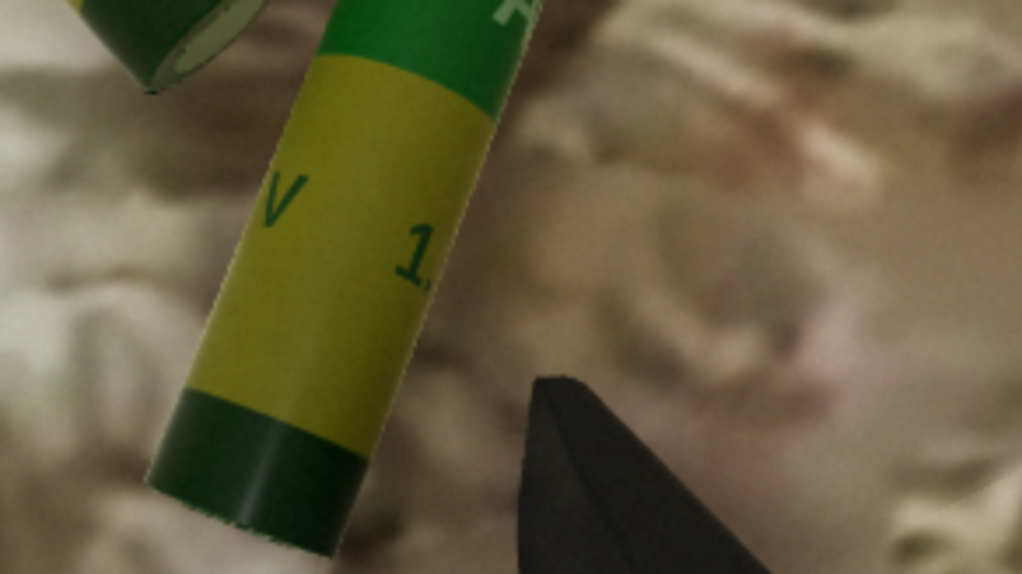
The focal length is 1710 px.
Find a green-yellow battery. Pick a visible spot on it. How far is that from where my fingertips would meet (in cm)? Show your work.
Where the fingertips would meet: pixel (258, 442), depth ≈ 11.7 cm
Green-yellow battery: pixel (239, 404), depth ≈ 11.2 cm
Forward = object depth − fingertip depth = 11.2 − 11.7 = -0.5 cm
Right of the fingertips ≈ -0.1 cm
Down from the fingertips ≈ -0.3 cm
Distance = √(forward² + right² + down²) = √((-0.5)² + (-0.1)² + (-0.3)²) = 0.6 cm
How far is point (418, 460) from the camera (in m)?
0.124
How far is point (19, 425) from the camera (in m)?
0.125
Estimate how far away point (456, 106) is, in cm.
11.6
